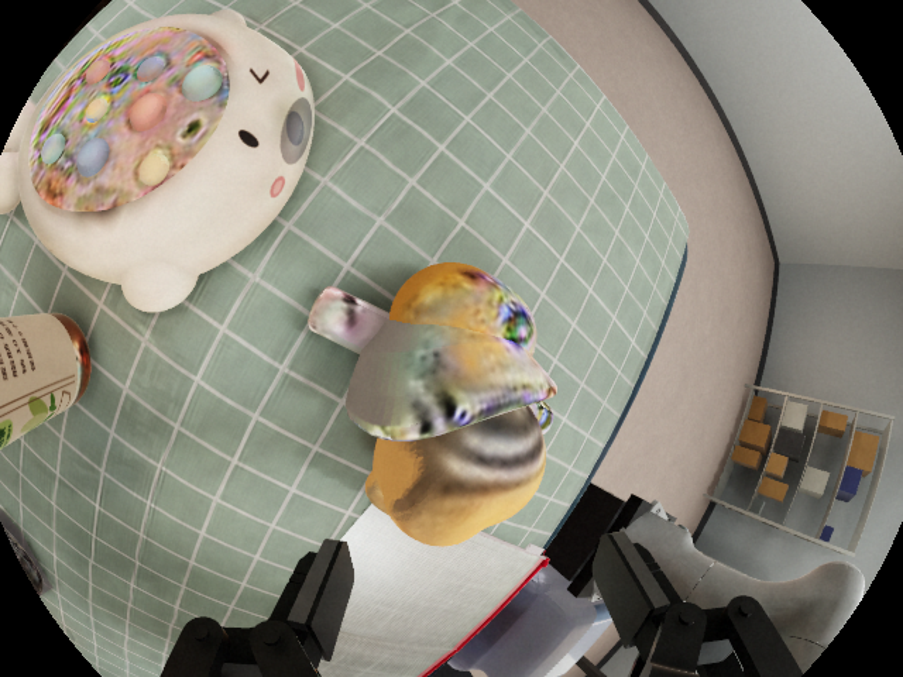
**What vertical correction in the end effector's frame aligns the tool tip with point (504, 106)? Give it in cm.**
The up/down offset of point (504, 106) from the tool axis, in the end effector's frame, is 25.1 centimeters up.

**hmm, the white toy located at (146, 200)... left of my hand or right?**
Relative to the gripper, the white toy located at (146, 200) is on the left.

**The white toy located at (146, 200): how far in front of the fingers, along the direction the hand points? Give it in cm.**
To be level with the white toy located at (146, 200), the gripper must still advance 3.1 centimeters.

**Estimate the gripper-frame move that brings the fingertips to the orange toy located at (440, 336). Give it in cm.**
The TCP reaches the orange toy located at (440, 336) after a tool-frame translation of 1.3 centimeters to the left, 6.5 centimeters up and 6.4 centimeters forward.

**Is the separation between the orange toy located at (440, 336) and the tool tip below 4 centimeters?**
no

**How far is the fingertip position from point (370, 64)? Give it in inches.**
Straight-line range from the fingertips to point (370, 64): 12.1 inches.

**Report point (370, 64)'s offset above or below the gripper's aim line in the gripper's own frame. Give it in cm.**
The TCP, moving up or down in the gripper's frame to center on point (370, 64), needs to go 26.6 centimeters up.

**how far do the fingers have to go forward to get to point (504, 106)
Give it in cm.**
The gripper's remaining advance to be level with point (504, 106) is 18.6 centimeters.

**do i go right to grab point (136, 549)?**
no

